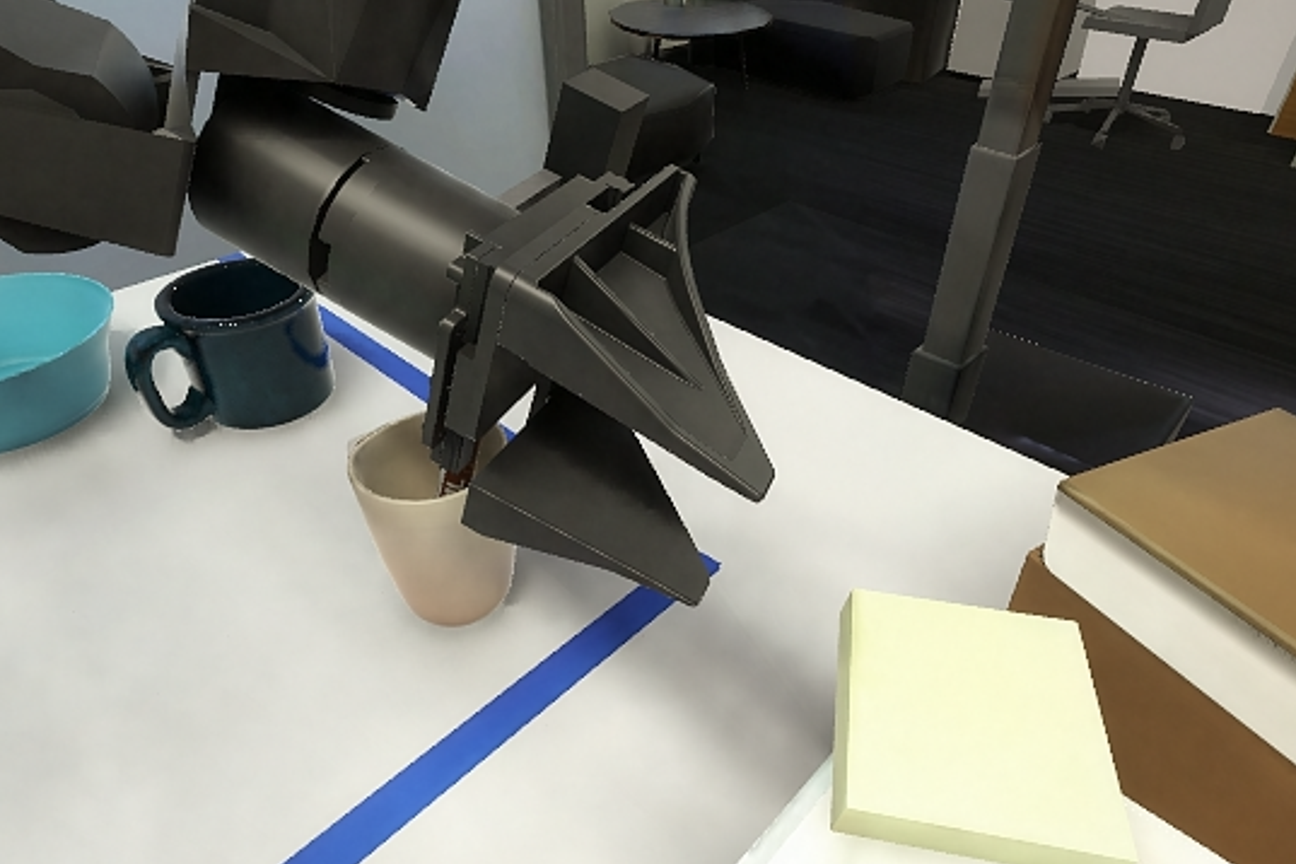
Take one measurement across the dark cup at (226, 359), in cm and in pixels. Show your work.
Physical size ≈ 12.3 cm
Opposite edges: (208, 265), (241, 429)
Size in the image = √((241 − 208)² + (429 − 265)²) = 167 px
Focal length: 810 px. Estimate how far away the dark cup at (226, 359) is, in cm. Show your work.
Depth = focal length × physical size ÷ size in the image = 810 × 12.3 ÷ 167 = 59.7 cm
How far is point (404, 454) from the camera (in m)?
0.446
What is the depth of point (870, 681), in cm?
24.4
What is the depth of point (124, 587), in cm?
46.7
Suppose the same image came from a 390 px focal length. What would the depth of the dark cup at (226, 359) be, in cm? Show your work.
Depth = focal length × physical size ÷ size in the image = 390 × 12.3 ÷ 167 = 28.7 cm
